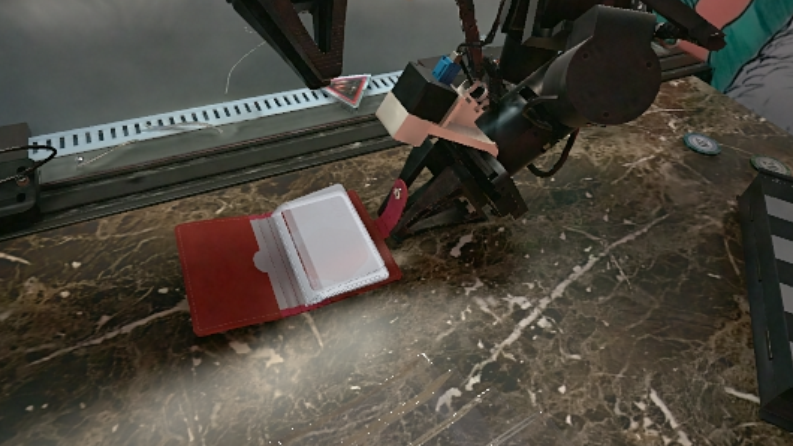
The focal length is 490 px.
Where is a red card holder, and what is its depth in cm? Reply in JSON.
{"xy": [219, 256], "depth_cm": 37.5}
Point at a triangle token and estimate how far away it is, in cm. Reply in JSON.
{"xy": [338, 90], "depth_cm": 56.0}
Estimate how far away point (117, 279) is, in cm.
36.6
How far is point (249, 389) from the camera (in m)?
0.315
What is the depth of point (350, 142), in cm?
50.8
